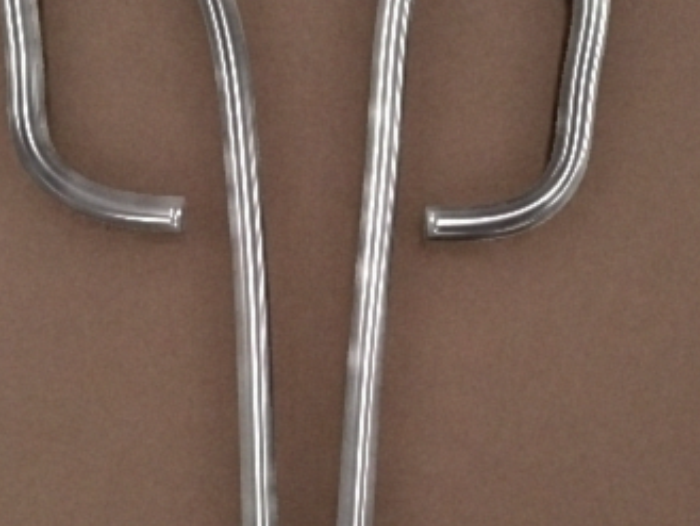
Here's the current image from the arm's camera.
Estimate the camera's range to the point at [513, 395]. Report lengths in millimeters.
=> 123 mm or so.
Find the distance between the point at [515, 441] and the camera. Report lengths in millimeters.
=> About 123 mm from the camera.
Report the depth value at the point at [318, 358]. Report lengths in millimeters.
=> Looks like 123 mm.
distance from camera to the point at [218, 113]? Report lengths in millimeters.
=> It's about 125 mm away.
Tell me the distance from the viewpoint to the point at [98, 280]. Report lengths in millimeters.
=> Looks like 123 mm.
